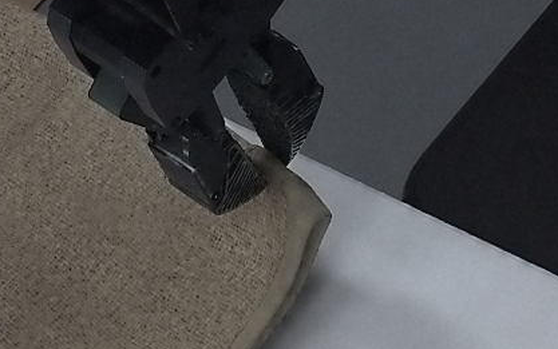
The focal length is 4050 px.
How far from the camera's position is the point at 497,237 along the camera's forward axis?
2.368 m

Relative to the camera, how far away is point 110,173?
5.929 feet

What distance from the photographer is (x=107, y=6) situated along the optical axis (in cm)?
157.2

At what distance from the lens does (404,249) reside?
5.713 ft

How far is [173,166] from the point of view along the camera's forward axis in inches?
65.70

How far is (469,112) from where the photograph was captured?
2441 millimetres

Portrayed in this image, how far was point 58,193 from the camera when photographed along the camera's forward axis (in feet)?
5.957

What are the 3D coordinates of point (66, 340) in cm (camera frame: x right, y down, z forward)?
(-9.3, 7.2, 176.6)

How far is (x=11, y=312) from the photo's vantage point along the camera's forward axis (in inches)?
70.23

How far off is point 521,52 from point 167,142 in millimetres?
819

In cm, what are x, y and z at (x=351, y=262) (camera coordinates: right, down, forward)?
(3.1, 3.8, 174.9)

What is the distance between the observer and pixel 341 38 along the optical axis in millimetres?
2992

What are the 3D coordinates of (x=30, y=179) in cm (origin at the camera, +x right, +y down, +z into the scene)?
(-11.2, 0.2, 182.8)
